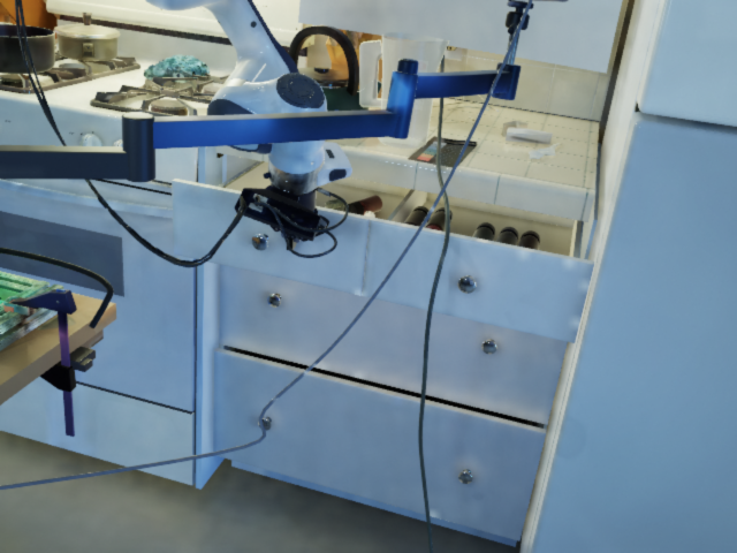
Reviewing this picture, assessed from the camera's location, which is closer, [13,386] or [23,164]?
[23,164]

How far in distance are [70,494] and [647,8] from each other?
1678 millimetres

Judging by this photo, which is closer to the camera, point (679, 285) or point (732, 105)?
point (732, 105)

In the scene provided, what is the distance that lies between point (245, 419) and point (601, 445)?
85.4cm

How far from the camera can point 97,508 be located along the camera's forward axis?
183.1cm

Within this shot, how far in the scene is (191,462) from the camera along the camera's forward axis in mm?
1830

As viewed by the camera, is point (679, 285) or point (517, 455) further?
point (517, 455)

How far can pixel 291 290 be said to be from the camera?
1.638 m

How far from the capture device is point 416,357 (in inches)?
63.59

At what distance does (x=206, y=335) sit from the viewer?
66.73 inches

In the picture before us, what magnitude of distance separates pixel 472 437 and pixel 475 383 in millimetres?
123

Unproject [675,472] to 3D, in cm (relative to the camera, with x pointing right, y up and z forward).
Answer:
(51.9, -33.2, 127.1)

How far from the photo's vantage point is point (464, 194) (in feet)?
4.671

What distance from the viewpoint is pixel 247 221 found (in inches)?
53.87

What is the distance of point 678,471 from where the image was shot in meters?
1.268

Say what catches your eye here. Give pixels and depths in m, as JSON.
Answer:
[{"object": "stove grate", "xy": [108, 97], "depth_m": 1.612}]

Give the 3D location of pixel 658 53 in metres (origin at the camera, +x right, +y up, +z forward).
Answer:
(0.400, 0.308, 1.038)

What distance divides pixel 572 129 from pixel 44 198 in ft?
4.028
